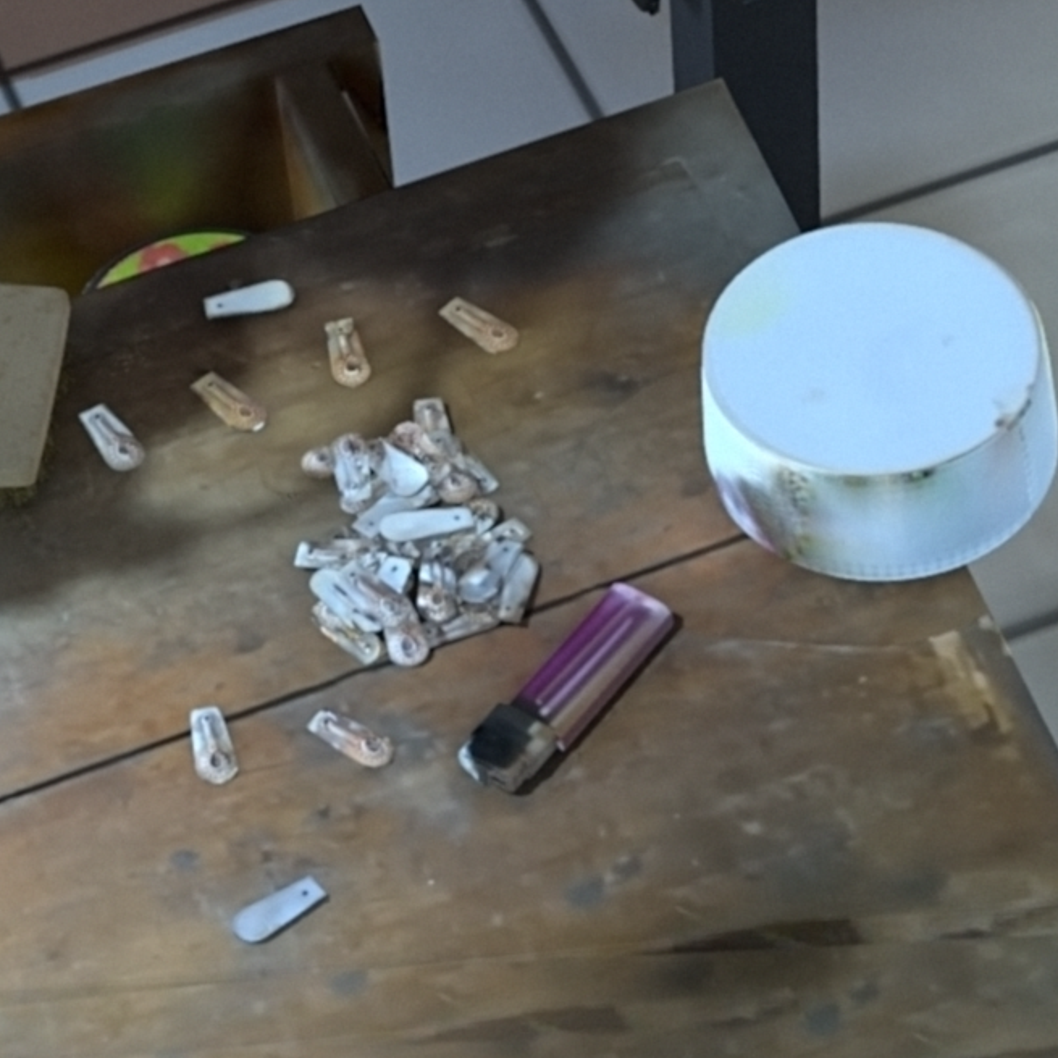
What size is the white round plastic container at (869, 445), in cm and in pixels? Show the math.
Physical size ≈ 10.4 cm
Edge pixels: (703, 401), (1054, 401)
Size in the image = 1054 - 703 = 351 px
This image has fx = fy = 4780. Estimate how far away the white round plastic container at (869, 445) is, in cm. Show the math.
Depth = focal length * physical size / size in the image = 4780 * 10.4 / 351 = 141.6 cm
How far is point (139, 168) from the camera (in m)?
1.654
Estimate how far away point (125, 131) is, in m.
1.638
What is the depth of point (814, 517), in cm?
140.5
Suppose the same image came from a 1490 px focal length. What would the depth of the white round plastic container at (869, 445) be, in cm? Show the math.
Depth = focal length * physical size / size in the image = 1490 * 10.4 / 351 = 44.1 cm
